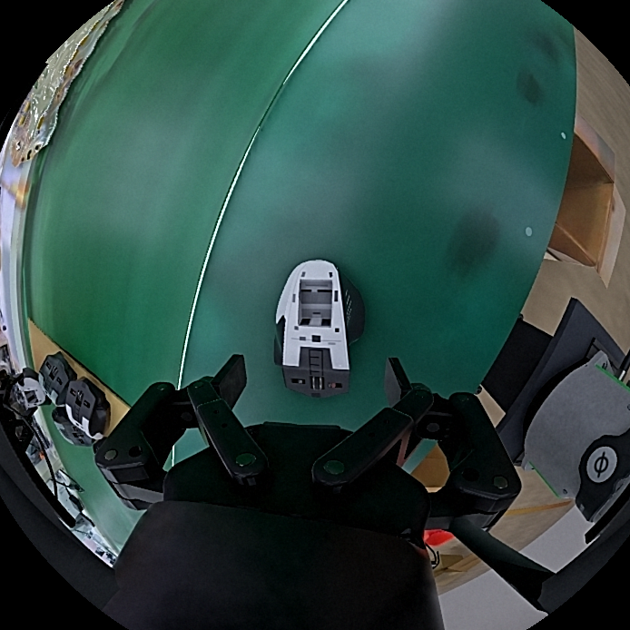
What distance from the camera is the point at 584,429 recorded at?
0.447 ft

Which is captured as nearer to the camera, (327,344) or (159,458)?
(159,458)

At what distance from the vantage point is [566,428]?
0.519 feet

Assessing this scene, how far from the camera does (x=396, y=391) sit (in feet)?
0.393

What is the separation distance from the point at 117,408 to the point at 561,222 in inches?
55.37

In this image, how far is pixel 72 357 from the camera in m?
0.263

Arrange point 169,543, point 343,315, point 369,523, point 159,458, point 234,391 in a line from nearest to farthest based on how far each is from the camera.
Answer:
1. point 169,543
2. point 369,523
3. point 159,458
4. point 234,391
5. point 343,315

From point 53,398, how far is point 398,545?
0.472 metres

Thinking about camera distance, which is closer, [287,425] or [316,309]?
[287,425]

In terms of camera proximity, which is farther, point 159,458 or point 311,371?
point 311,371

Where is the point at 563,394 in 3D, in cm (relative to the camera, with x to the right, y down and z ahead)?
(26.7, 8.9, 17.9)

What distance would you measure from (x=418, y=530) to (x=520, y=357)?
0.389 metres

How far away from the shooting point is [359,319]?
208 millimetres

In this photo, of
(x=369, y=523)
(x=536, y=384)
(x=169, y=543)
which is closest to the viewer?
(x=169, y=543)

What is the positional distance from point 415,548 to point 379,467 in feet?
0.121

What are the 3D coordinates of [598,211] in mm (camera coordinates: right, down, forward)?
(989, -362, 453)

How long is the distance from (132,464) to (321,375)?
0.488 feet

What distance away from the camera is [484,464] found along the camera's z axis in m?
0.059

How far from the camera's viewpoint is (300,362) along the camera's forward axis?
0.188 m

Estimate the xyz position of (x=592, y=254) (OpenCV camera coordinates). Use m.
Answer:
(0.918, -0.197, 0.485)

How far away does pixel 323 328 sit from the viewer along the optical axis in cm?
17.6

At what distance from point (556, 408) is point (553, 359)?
0.060m

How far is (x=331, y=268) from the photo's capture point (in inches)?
7.35
